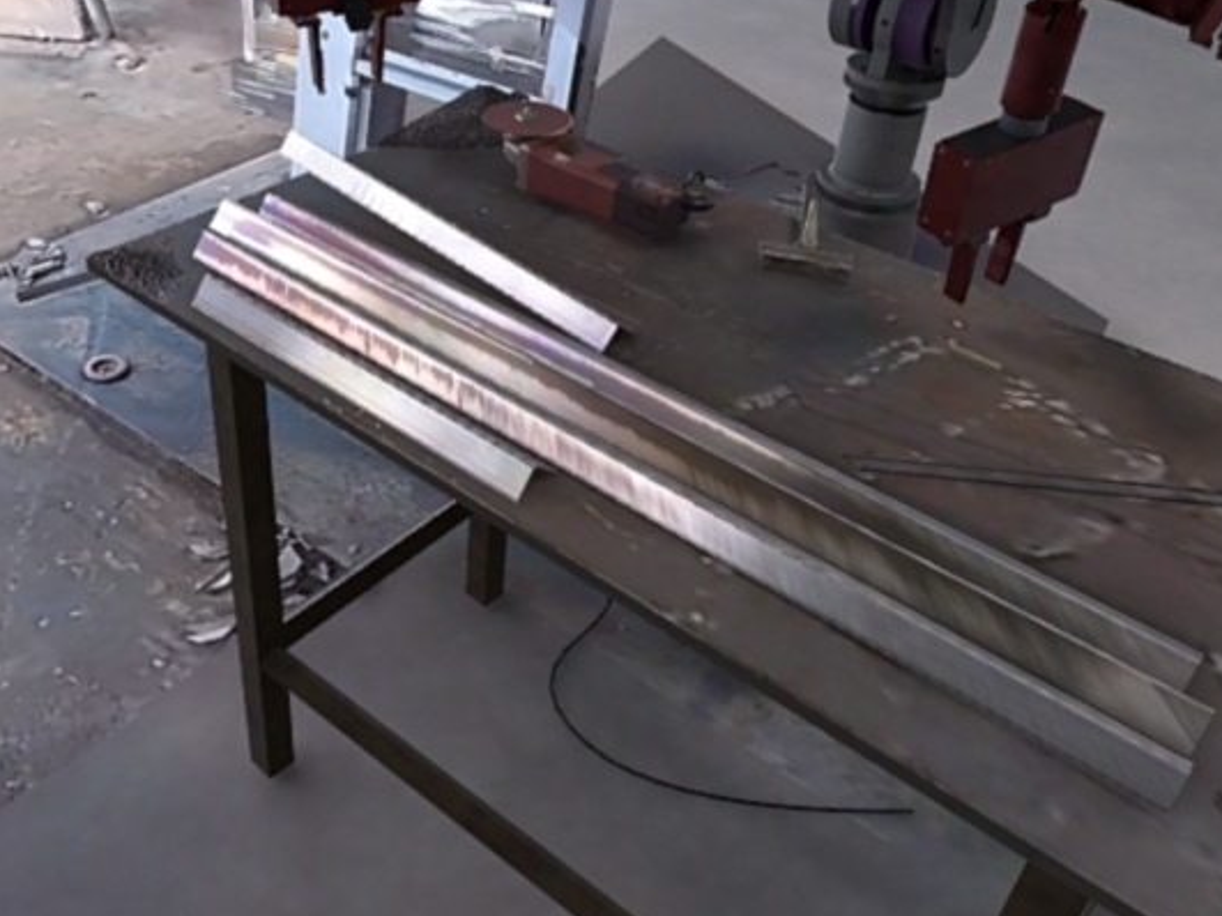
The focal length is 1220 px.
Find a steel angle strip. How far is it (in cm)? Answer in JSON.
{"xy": [712, 470], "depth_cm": 99.6}
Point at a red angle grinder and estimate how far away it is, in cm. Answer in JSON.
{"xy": [620, 201], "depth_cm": 135.4}
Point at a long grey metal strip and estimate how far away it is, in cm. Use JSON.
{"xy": [396, 208], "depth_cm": 137.3}
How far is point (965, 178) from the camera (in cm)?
101.8
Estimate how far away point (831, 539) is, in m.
0.937
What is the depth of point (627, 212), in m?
1.354
